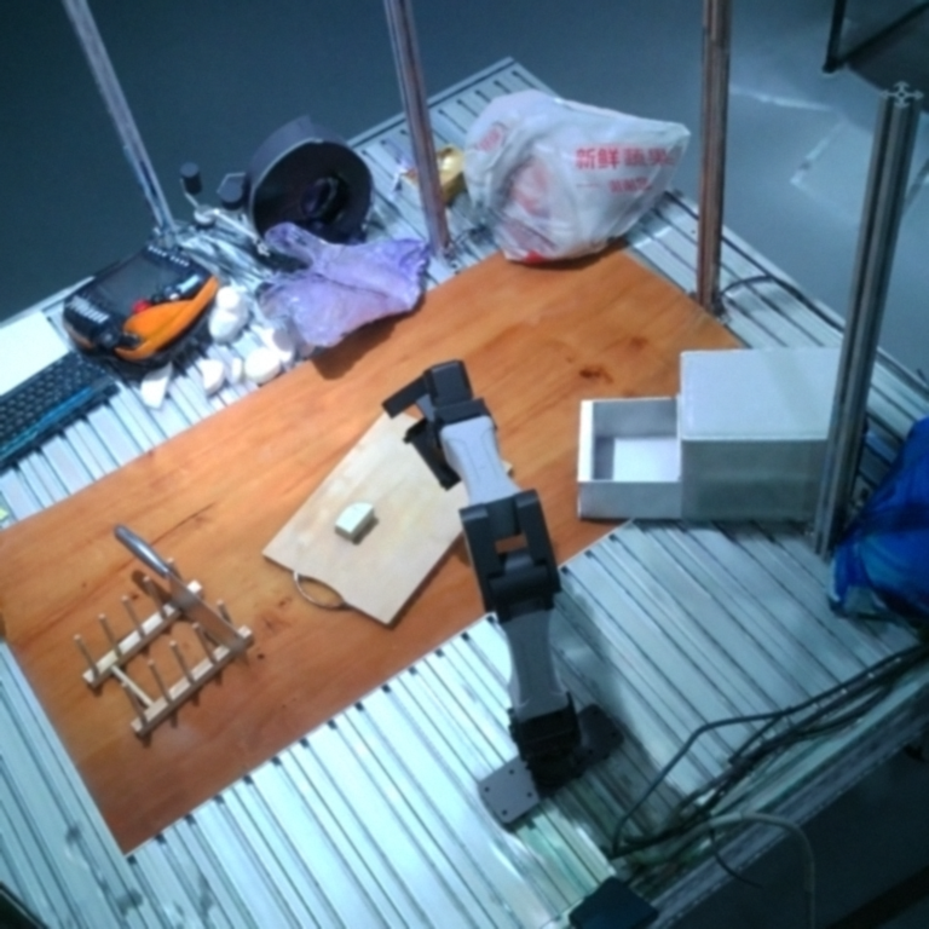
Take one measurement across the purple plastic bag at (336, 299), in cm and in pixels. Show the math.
Physical span: about 17.6 cm
Edges: (331, 346), (344, 244)
Span in the image = sqrt((344 - 331)^2 + (346 - 244)^2) = 103 px
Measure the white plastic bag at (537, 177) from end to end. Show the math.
Physical span: about 34.7 cm
Edges: (463, 160), (653, 205)
Span in the image = sqrt((653 - 463)^2 + (205 - 160)^2) = 195 px
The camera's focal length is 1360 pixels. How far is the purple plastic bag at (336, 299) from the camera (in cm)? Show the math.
Depth = focal length * physical span / span in the image = 1360 * 17.6 / 103 = 232.4 cm
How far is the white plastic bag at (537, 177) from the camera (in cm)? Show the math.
Depth = focal length * physical span / span in the image = 1360 * 34.7 / 195 = 242.0 cm
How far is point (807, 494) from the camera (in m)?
1.94
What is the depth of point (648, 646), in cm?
190.0
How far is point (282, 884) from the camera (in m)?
1.75
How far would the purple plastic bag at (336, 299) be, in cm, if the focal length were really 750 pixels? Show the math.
Depth = focal length * physical span / span in the image = 750 * 17.6 / 103 = 128.2 cm
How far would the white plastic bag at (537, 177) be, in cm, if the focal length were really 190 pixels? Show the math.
Depth = focal length * physical span / span in the image = 190 * 34.7 / 195 = 33.8 cm
